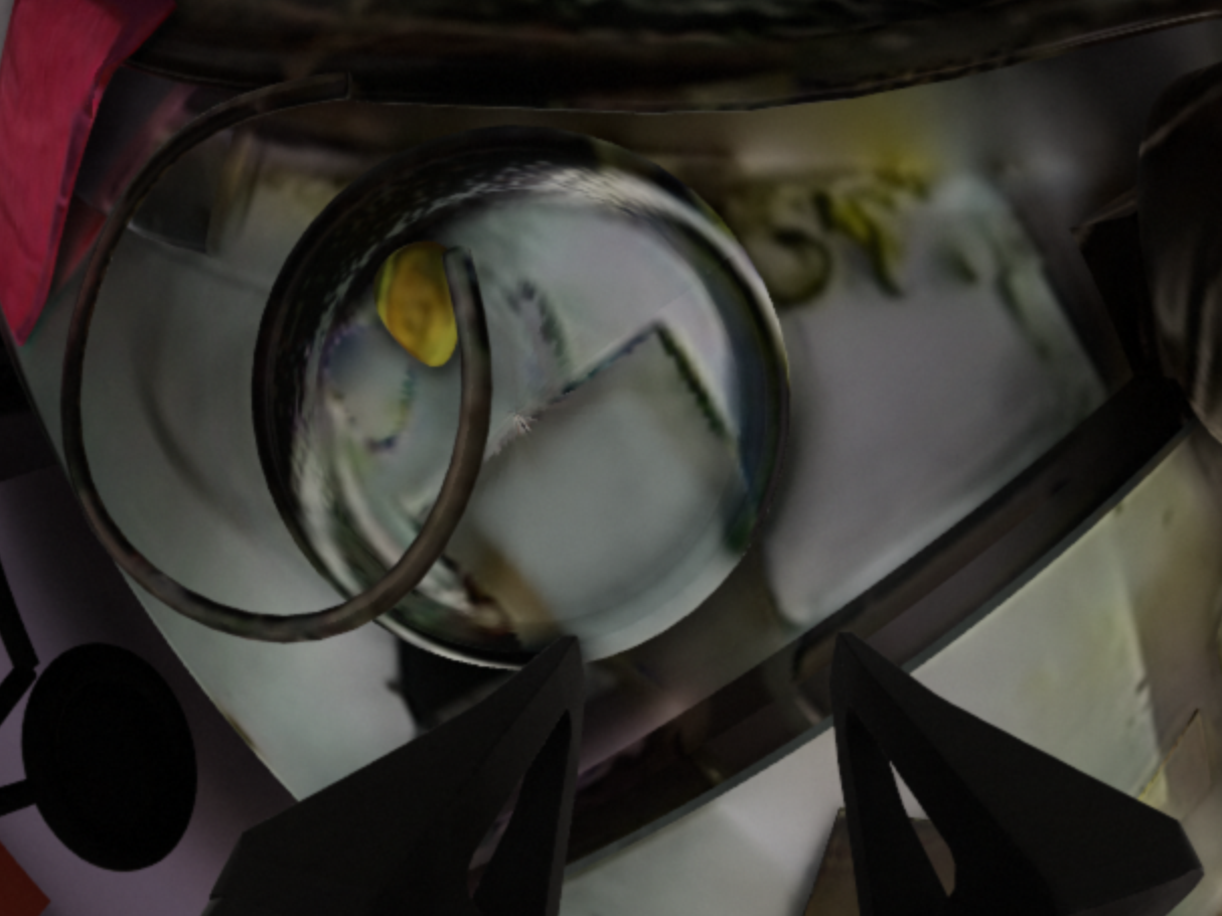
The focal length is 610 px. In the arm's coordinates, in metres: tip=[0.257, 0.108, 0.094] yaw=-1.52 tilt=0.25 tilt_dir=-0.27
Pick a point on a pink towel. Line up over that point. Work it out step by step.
Pink towel: pixel (25, 302)
Spot straight below the gripper: (687, 552)
Error right in the image ~ -0.279 m
Error up in the image ~ 0.114 m
Image right, in the arm's axes = (cos(yaw), sin(yaw)) = (cos(-1.52), sin(-1.52)) = (0.051, -0.999)
Image up, in the arm's axes = (-sin(yaw), cos(yaw)) = (0.999, 0.051)
Move = error right * image right + error up * image up = -0.279 * (0.051, -0.999) + 0.114 * (0.999, 0.051) = (0.100, 0.285) m
Goal = tip + move = (0.257, 0.108) + (0.100, 0.285) = (0.357, 0.393) m
Distance to move = sqrt(0.100**2 + 0.285**2) = 0.302 m
Lined up to begin with (within 0.02 m)? 0.302 >= 0.02, so no
